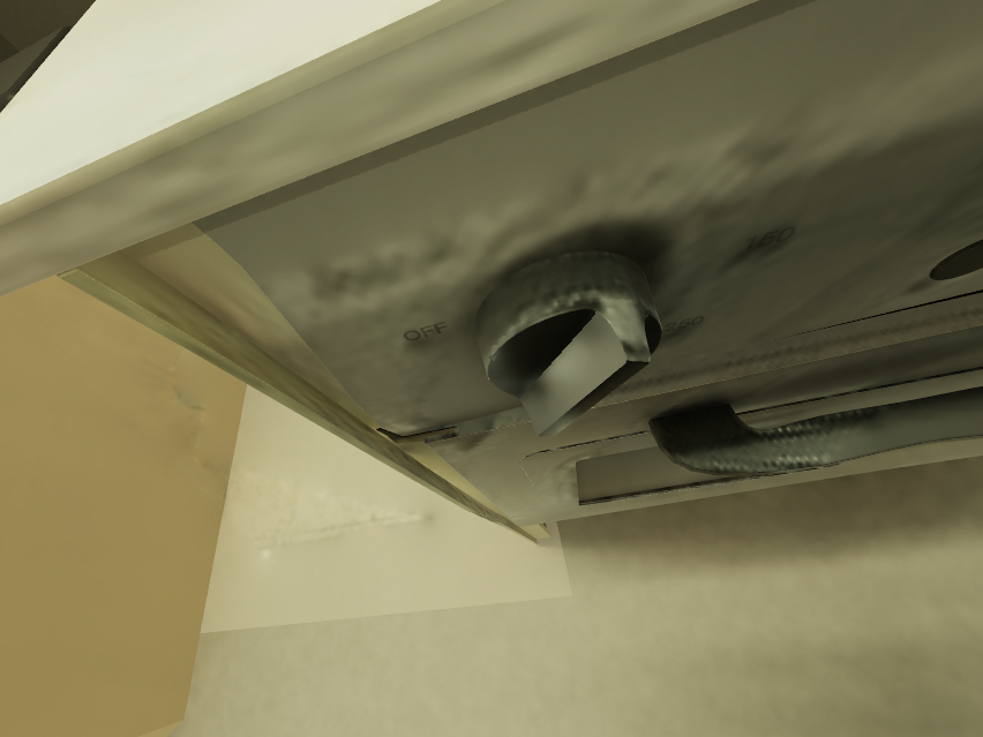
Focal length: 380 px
gripper aperture needed for the gray stove knob at <583, 309>?
Answer:
3.9 cm
